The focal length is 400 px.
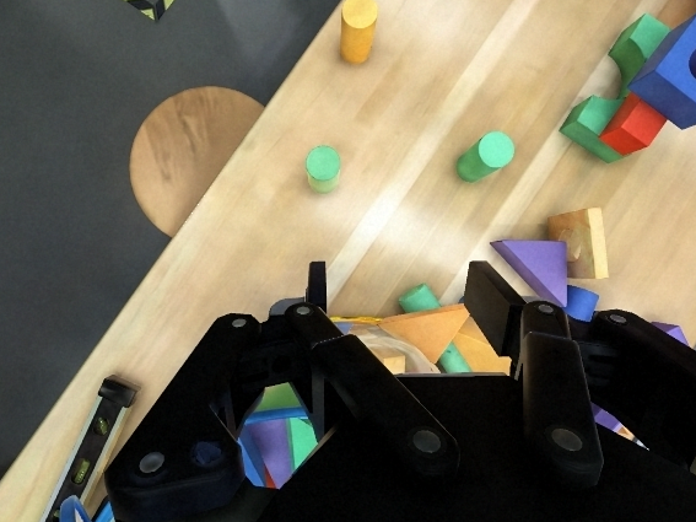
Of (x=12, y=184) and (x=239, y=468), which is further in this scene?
(x=12, y=184)

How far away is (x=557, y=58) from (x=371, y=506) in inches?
23.05

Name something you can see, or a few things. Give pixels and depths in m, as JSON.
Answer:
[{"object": "orange cylinder", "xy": [356, 26], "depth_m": 0.417}, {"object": "black spirit level", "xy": [93, 448], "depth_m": 0.449}, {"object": "blue block", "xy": [686, 58], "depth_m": 0.398}, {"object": "green cylindrical block", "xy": [424, 295], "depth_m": 0.453}, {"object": "orange block", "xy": [583, 218], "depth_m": 0.433}, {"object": "purple block", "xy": [546, 261], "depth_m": 0.461}]

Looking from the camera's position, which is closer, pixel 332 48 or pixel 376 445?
pixel 376 445

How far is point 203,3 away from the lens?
59.42 inches

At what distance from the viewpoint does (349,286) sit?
1.593 ft

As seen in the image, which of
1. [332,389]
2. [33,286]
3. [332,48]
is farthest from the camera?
[33,286]

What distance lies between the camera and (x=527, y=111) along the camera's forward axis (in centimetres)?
50.1

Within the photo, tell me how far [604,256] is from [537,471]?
1.390 ft

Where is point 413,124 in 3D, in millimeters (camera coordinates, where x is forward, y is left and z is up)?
(494, -79, 168)

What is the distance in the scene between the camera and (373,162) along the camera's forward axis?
490 millimetres

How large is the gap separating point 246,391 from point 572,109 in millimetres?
541

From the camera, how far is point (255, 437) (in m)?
0.351

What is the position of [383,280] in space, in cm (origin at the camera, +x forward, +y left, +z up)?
(48.8, -4.3, -2.4)

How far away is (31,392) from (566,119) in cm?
183.3

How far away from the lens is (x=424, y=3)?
497 millimetres

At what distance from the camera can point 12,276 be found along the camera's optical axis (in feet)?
4.678

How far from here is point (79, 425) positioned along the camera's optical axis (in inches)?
18.32
